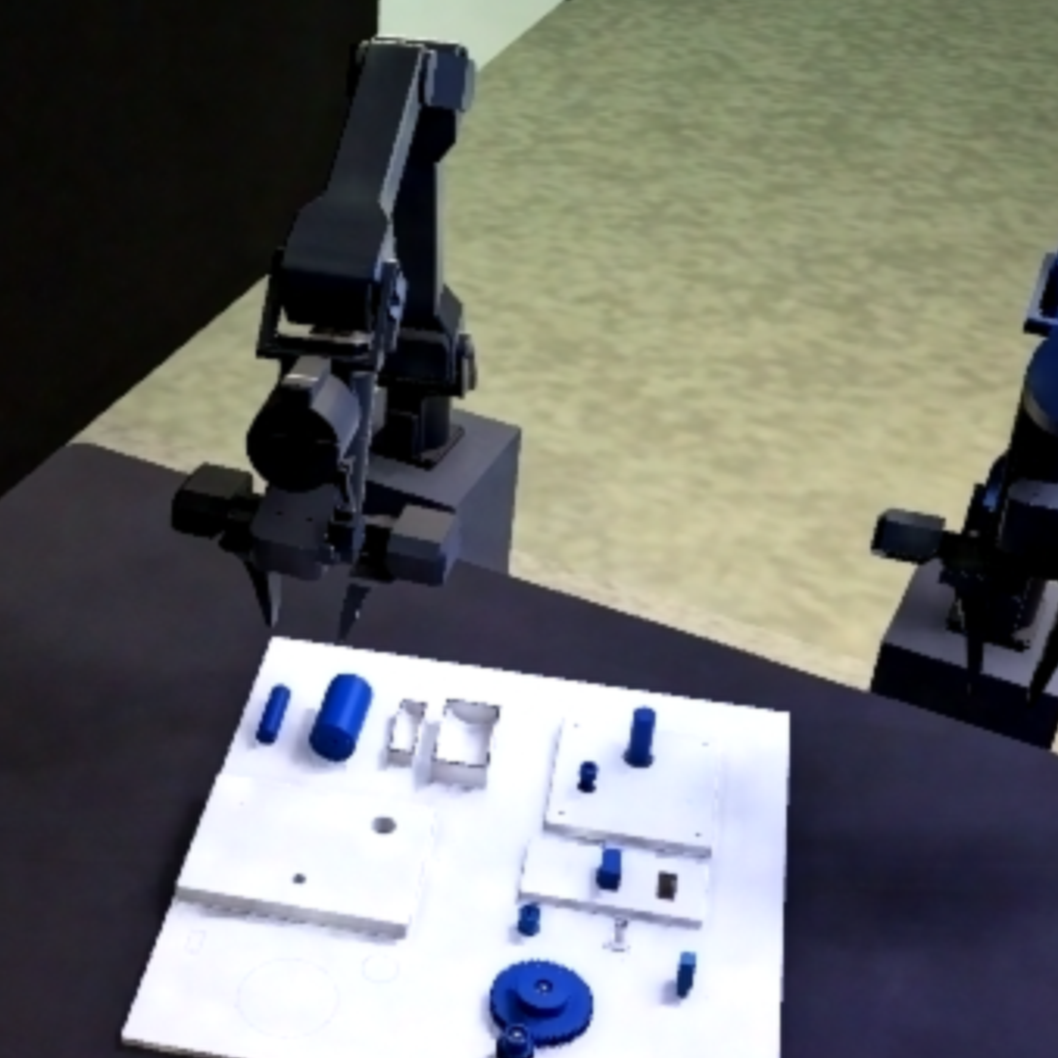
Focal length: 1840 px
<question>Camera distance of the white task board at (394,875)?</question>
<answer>117.9 cm</answer>
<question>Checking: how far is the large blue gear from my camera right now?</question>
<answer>109.7 cm</answer>
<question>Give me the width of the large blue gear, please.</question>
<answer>6.2 cm</answer>
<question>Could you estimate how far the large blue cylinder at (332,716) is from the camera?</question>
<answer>126.7 cm</answer>
